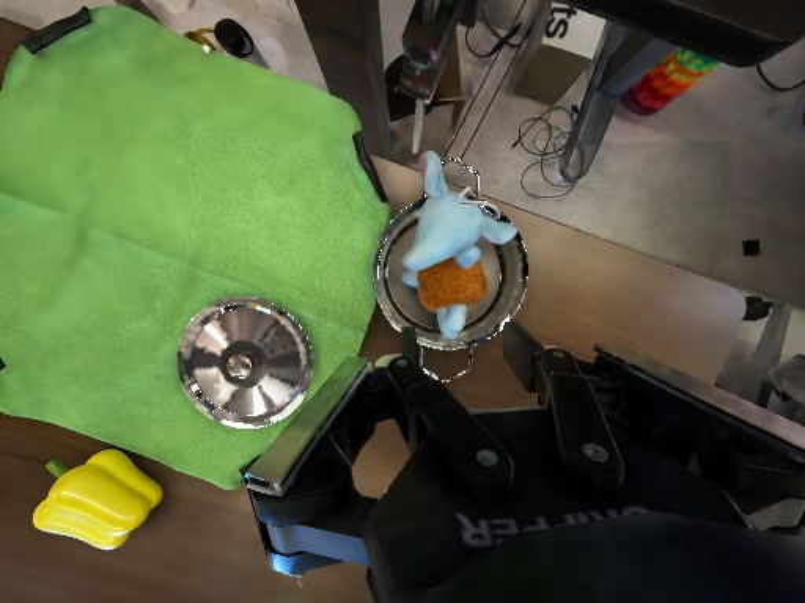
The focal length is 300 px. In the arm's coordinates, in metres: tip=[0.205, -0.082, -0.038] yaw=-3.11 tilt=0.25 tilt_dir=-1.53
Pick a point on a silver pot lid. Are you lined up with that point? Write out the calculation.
Silver pot lid: at (253, 374)
Where the gripper would land: (451, 331)
Error right in the picture ≈ -0.140 m
Error up in the picture ≈ -0.029 m
Picture right, in the arm's axes = (cos(yaw), sin(yaw)) = (cos(-3.11), sin(-3.11)) = (-1.000, -0.032)
Picture up, in the arm's axes = (-sin(yaw), cos(yaw)) = (0.032, -1.000)
Move = error right × picture right + error up × picture up = -0.140 × (-1.000, -0.032) + (-0.029) × (0.032, -1.000) = (0.139, 0.033) m
Goal = tip + move = (0.205, -0.082) + (0.139, 0.033) = (0.344, -0.049) m
Distance to move = √(0.139² + 0.033²) = 0.143 m
Lined up (within 0.02 m)? 0.143 ≥ 0.02, so no
